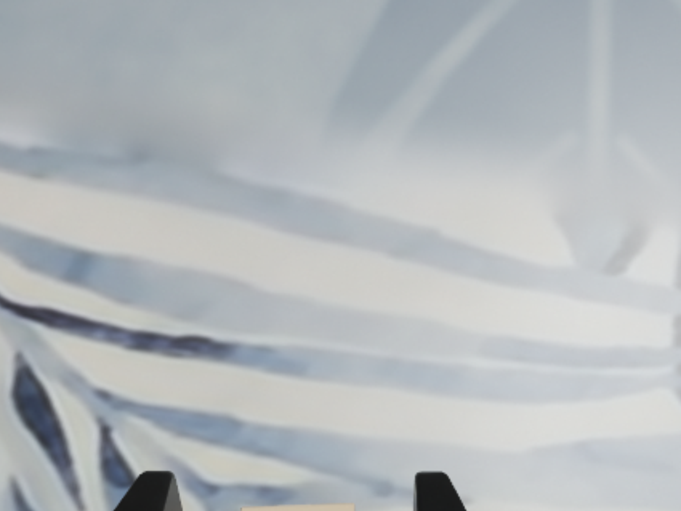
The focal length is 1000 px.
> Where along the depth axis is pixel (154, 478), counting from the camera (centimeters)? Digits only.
12.3
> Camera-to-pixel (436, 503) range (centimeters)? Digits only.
11.8
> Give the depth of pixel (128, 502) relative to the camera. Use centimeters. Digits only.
11.9
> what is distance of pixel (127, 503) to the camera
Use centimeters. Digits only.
11.9
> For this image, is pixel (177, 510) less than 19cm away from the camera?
Yes.
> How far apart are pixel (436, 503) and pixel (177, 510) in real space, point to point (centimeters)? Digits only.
3.4
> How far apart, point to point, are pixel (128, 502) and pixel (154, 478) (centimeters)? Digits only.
0.5
